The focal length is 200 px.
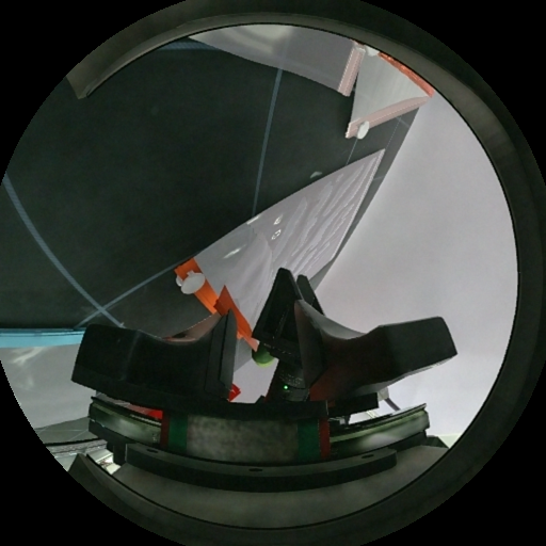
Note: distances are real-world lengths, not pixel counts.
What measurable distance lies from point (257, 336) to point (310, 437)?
0.175 metres

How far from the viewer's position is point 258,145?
84mm

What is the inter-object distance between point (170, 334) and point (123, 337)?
0.139 meters

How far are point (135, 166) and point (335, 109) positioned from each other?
121 millimetres

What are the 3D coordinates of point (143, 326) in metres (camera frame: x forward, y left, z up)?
(0.117, 0.093, -0.039)

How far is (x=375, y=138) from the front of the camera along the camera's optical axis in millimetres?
158

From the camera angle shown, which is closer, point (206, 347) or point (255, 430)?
point (255, 430)

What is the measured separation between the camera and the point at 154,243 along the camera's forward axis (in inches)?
3.24

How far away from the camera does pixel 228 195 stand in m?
0.097

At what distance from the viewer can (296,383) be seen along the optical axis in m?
0.213

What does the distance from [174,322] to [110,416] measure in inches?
5.03

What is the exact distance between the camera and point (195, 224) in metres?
0.095

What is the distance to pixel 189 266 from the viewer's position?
108 millimetres

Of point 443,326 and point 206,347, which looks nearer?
point 443,326

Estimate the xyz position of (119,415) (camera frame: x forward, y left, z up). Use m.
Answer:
(0.027, 0.035, -0.032)

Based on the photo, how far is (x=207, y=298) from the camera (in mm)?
151

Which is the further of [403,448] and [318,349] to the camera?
[318,349]
